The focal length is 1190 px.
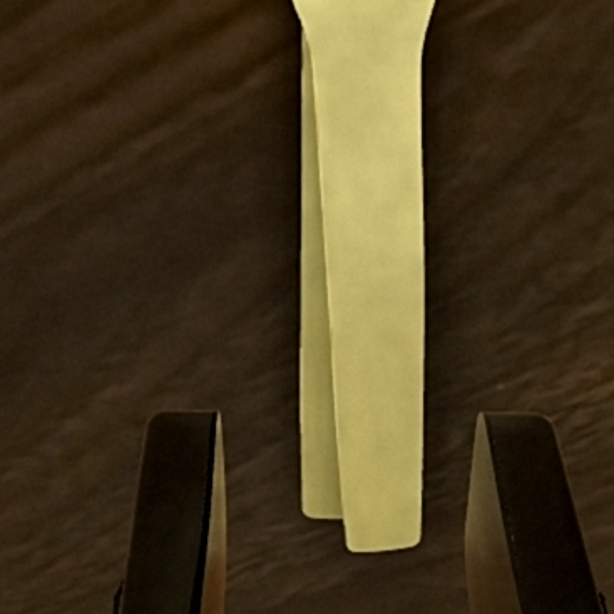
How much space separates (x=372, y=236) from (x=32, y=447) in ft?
0.227

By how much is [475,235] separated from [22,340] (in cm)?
6.5

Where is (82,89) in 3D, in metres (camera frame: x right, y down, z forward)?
(-0.028, -0.027, 0.146)

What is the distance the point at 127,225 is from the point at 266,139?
0.023 m

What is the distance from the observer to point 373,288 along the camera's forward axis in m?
0.148

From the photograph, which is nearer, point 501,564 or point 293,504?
point 501,564

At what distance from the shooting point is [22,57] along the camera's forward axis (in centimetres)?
14.3

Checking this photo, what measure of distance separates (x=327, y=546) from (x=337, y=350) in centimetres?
5.2

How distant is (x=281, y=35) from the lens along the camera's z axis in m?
0.142

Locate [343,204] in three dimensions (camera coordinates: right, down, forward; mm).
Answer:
(4, -12, 140)

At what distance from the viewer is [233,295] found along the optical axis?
16.5cm

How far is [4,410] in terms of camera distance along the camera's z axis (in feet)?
0.581

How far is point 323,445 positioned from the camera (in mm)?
176

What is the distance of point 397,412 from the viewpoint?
165 mm

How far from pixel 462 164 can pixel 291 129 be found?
0.023 metres

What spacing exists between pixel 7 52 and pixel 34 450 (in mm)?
66

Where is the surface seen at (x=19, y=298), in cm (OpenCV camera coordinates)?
(-4.0, -0.1, 16.5)

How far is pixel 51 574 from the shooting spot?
19.9 cm

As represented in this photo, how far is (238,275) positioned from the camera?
0.163 meters
